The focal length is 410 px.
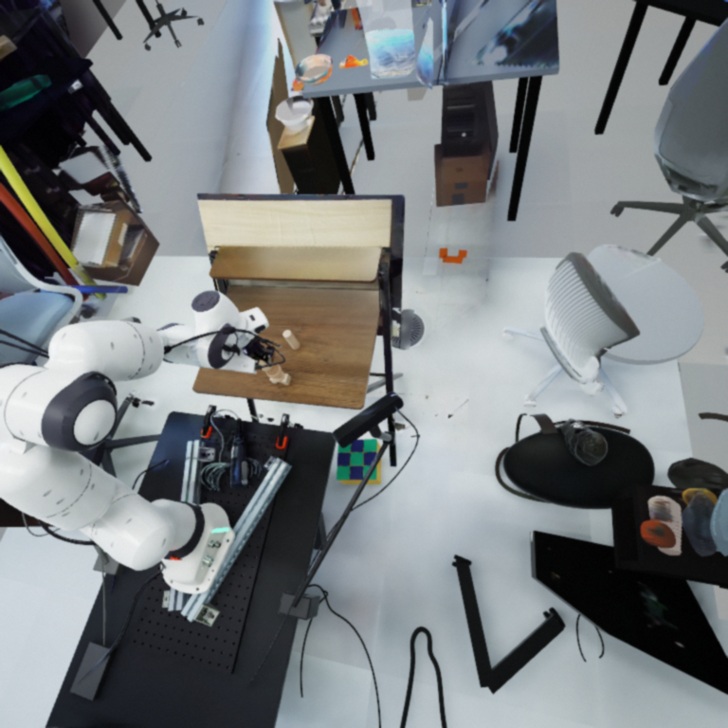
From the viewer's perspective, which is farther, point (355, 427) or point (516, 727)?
point (516, 727)

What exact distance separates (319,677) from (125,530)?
127.1 cm

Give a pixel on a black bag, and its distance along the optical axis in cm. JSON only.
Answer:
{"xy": [591, 464], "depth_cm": 155.4}

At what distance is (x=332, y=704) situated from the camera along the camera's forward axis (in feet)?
5.14

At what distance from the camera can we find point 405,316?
2.24 metres

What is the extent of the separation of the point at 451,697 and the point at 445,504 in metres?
0.67

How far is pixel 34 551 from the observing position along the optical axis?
2.07 m

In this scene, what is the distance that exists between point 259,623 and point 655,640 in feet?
4.34

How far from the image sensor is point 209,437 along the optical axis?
4.334 ft

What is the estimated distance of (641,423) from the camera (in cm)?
178.1

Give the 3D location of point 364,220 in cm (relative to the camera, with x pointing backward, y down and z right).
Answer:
(-138.8, -48.5, 0.2)

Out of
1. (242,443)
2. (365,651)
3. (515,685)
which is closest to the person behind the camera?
(242,443)

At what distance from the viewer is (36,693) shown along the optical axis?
5.846 feet

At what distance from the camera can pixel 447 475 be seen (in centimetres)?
184.2

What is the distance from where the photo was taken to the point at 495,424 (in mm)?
1899

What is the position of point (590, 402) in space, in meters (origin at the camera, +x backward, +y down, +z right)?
(-1.860, 0.174, 1.024)

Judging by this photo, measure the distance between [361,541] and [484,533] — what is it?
525 mm

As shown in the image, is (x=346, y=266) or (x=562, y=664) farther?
(x=562, y=664)
